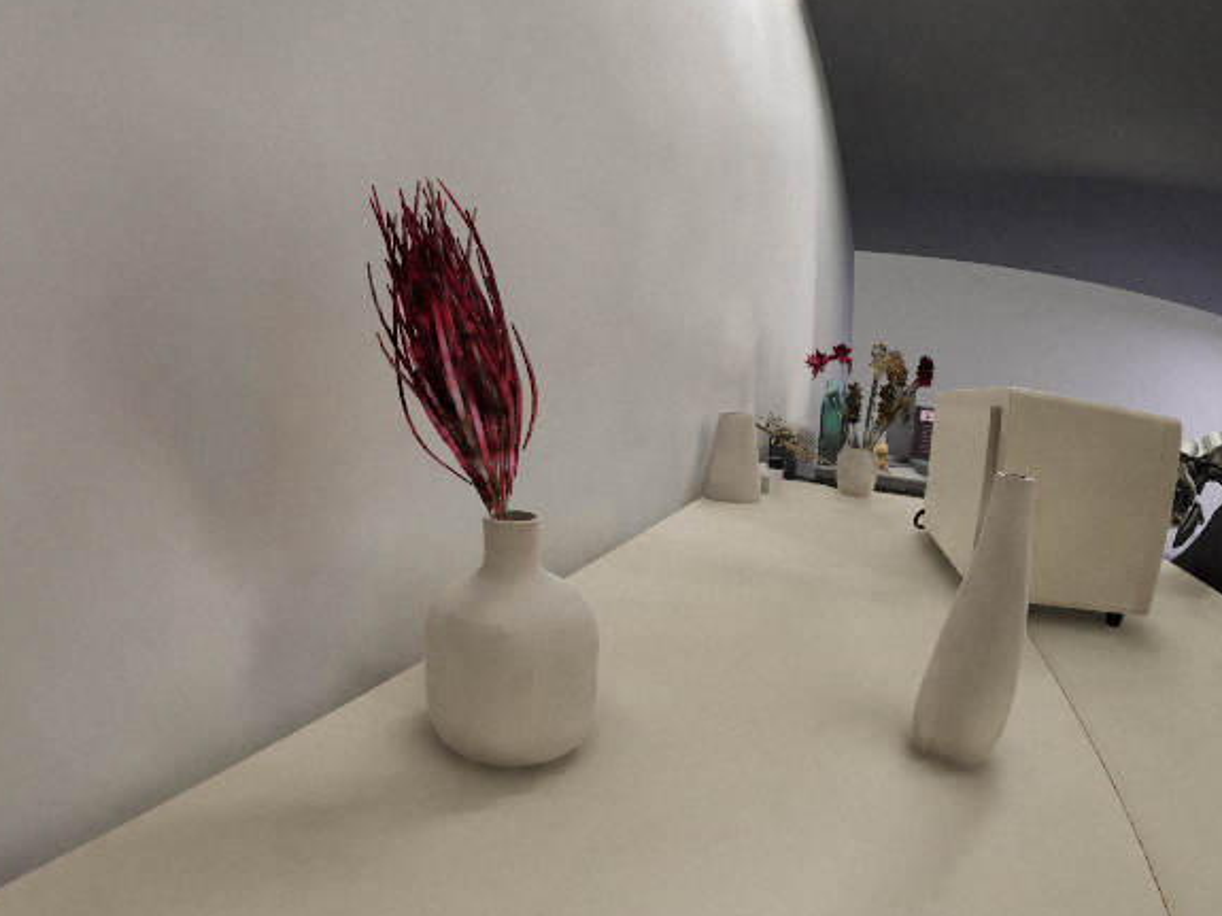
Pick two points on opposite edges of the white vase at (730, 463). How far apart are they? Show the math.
True span ≈ 12.6 cm
Edge pixels: (730, 412), (730, 503)
Span in the image = 503 - 412 = 91 px
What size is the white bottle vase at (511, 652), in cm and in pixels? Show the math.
True span ≈ 10.6 cm
Edge pixels: (511, 510), (511, 766)
Span in the image = 766 - 510 = 256 px
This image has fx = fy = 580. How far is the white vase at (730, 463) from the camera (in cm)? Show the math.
Distance = focal length × true span / span in the image = 580 × 12.6 / 91 = 80.3 cm
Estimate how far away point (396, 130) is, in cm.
25.5
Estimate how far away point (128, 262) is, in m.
0.15
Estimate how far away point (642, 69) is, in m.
0.50
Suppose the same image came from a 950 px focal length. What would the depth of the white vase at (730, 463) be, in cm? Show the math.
Distance = focal length × true span / span in the image = 950 × 12.6 / 91 = 131.5 cm
